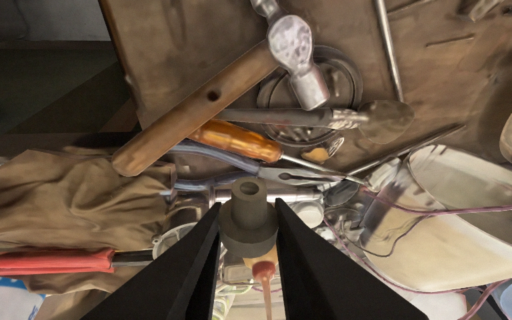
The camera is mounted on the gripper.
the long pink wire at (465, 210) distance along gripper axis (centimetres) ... 2.6
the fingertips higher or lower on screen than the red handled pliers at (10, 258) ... higher
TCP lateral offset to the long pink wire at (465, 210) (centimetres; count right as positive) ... 16.3
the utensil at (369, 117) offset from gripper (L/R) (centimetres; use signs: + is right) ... 10.1
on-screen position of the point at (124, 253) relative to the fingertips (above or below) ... below
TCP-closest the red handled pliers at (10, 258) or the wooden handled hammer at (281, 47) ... wooden handled hammer
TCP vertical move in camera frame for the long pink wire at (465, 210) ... down
